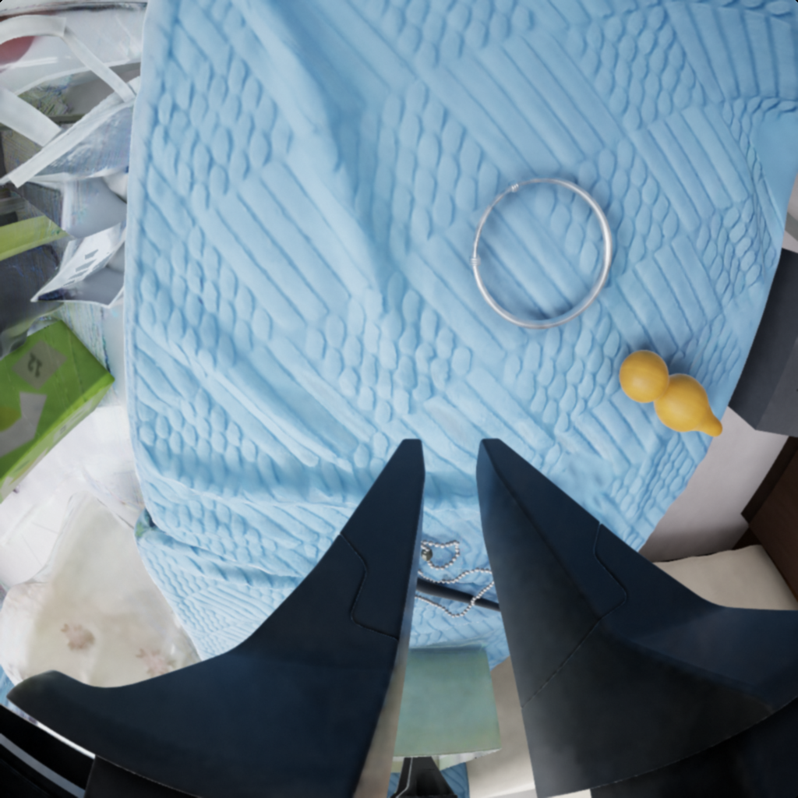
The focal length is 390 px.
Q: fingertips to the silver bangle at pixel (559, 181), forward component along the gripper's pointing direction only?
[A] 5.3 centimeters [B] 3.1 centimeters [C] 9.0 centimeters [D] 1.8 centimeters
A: C
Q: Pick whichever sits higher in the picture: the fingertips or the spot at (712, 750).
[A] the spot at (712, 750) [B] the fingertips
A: B
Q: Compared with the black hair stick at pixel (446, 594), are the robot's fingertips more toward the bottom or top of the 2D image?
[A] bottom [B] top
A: B
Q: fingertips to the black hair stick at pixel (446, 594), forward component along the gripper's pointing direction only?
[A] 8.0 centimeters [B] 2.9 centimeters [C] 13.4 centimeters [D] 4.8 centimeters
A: A
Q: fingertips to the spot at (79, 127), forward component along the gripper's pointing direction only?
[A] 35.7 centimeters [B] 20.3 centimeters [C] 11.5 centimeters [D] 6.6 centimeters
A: B
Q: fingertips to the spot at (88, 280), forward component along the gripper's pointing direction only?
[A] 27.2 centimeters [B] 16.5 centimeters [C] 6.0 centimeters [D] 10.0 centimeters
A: A
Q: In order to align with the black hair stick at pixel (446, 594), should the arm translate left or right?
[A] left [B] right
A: B
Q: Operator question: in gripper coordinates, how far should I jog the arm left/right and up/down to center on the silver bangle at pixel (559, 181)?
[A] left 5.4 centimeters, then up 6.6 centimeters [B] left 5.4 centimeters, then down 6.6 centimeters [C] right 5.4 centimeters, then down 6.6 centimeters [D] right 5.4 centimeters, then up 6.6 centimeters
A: D
